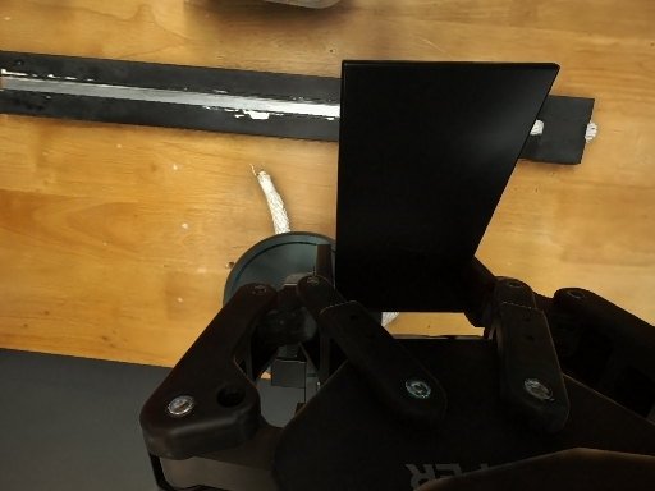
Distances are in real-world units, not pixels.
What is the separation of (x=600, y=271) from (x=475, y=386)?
0.437 m

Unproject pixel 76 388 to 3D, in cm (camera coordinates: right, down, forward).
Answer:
(-44.1, 25.0, 57.7)

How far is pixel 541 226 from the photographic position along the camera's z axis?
0.393 m

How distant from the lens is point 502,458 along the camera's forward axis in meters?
0.061

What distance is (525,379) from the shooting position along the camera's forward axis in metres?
0.071

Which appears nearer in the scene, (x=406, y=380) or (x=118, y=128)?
(x=406, y=380)

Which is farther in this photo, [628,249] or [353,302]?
[628,249]

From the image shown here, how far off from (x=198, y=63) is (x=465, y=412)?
1.418 ft

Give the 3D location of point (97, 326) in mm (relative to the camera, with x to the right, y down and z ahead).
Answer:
(-311, 110, 446)

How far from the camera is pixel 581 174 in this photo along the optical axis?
1.246ft

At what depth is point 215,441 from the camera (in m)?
0.067

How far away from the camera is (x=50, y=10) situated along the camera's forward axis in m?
0.376

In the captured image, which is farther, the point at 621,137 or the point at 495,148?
the point at 621,137

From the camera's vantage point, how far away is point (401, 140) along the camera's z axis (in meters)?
0.104

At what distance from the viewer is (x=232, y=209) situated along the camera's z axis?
408mm

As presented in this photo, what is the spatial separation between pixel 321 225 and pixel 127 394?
19.06 inches

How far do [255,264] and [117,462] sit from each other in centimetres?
43.5
